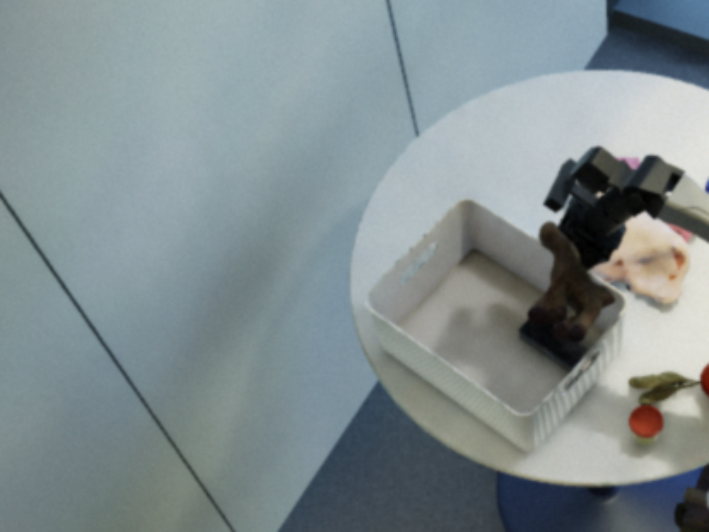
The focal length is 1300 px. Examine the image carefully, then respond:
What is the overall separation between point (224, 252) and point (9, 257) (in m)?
0.629

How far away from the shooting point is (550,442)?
2.245m

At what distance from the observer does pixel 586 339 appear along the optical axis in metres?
2.337

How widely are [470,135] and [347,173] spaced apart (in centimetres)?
44.4

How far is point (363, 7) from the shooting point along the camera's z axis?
9.120 feet

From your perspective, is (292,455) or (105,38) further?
(292,455)

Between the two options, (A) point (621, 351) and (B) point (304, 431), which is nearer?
(A) point (621, 351)

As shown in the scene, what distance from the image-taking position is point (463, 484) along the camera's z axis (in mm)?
3413

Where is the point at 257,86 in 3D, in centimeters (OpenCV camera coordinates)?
(-18.9, -35.0, 254.5)

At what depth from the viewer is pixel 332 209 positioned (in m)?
3.008

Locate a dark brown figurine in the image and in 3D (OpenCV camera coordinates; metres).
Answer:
(554, 308), at (0.326, 0.070, 2.107)

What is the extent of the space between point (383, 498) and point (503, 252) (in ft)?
3.997

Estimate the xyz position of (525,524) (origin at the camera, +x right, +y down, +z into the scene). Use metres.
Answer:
(0.437, 0.661, 3.305)

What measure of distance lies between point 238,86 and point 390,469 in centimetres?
136.3

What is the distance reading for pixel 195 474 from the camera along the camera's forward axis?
2930 millimetres

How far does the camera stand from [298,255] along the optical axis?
295.1 cm

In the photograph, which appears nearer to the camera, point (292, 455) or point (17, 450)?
point (17, 450)

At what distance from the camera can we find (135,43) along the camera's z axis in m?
2.184

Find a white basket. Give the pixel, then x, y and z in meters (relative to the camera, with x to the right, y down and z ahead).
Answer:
[530, 394], at (0.313, 0.228, 2.298)
